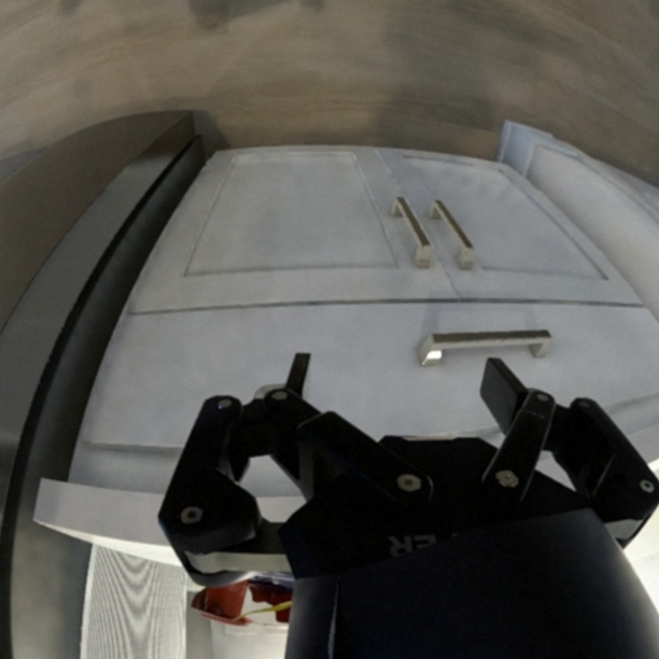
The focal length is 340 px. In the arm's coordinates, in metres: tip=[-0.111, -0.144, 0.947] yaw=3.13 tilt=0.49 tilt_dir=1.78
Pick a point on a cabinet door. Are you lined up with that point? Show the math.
Cabinet door: at (222, 255)
Where the gripper would land: (320, 96)
Offset right in the image ≈ -0.157 m
Offset up in the image ≈ -0.110 m
Image right, in the arm's axes = (cos(yaw), sin(yaw)) = (cos(3.13), sin(3.13)) = (-1.000, 0.012)
Image up, in the arm's axes = (-sin(yaw), cos(yaw)) = (-0.012, -1.000)
Move = offset right × image right + offset up × image up = -0.157 × (-1.000, 0.012) + (-0.110) × (-0.012, -1.000) = (0.158, 0.108) m
Target = tip + move = (-0.111, -0.144) + (0.158, 0.108) = (0.047, -0.036) m
Distance to move = √(0.158² + 0.108²) = 0.191 m
Lined up (within 0.02 m)? 0.191 ≥ 0.02, so no
